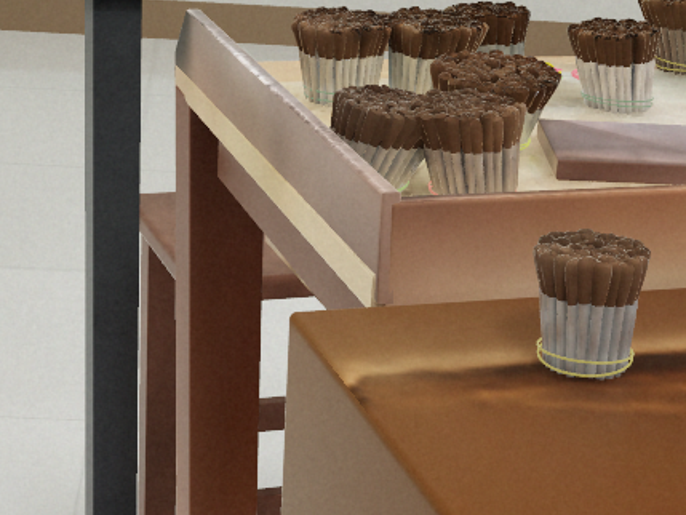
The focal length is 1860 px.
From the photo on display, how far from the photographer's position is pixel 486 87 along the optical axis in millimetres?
1136

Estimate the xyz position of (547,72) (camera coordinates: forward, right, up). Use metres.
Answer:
(1.172, 0.129, 0.116)

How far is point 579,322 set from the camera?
33.61 inches

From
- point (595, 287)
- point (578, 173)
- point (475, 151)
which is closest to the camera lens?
point (595, 287)

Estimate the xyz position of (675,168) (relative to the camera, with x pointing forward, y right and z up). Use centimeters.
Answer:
(113.9, 20.4, 5.4)

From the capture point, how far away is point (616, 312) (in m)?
0.854

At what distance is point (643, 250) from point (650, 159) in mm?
296

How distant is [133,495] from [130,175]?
0.315 metres

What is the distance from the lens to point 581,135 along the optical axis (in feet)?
3.918

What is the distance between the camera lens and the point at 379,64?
1.281 meters

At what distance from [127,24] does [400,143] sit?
606mm

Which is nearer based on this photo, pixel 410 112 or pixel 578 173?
pixel 410 112

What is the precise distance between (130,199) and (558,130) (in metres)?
0.566

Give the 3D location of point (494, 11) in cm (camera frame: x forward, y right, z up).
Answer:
(132.3, 10.8, 17.4)

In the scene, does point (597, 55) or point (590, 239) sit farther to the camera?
point (597, 55)

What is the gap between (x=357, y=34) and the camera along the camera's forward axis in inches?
49.25

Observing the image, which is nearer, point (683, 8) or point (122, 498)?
point (683, 8)

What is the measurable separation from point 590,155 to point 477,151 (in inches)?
4.87

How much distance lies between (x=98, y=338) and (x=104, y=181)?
148 millimetres

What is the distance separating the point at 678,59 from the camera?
1.427 metres

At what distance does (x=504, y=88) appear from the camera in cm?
113.5

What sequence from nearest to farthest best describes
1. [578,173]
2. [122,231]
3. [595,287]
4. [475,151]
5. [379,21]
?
[595,287] → [475,151] → [578,173] → [379,21] → [122,231]

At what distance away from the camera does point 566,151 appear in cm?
115.6
